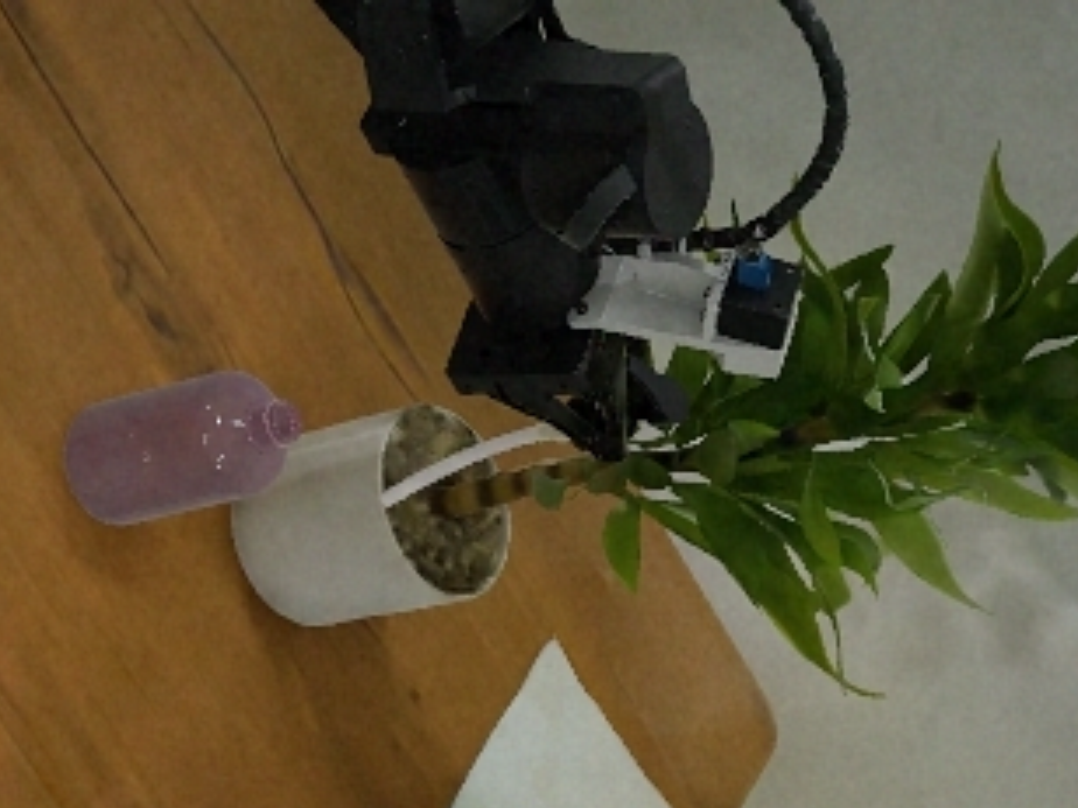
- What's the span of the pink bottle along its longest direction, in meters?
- Estimated 0.13 m.
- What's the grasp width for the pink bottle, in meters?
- Looks like 0.06 m.
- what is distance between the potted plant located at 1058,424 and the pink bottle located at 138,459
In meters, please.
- I'd say 0.47 m.
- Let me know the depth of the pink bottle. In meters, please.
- Roughly 2.37 m from the viewpoint.
